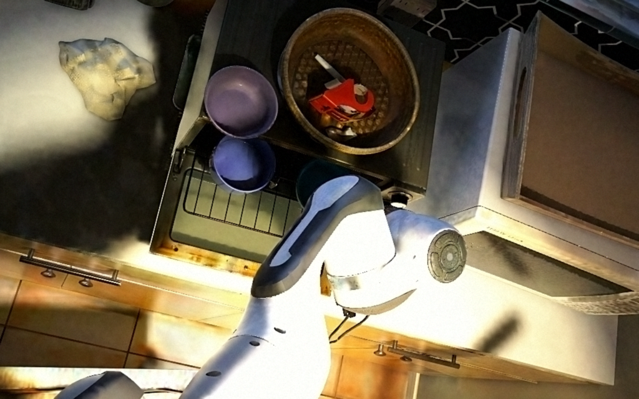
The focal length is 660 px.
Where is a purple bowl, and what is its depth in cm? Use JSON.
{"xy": [232, 112], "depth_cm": 104.6}
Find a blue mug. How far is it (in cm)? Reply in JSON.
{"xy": [247, 168], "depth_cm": 115.1}
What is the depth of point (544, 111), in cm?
123.9
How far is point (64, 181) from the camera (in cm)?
117.5
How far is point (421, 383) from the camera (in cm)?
233.0
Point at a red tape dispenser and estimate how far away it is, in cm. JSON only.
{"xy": [339, 93], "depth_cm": 105.6}
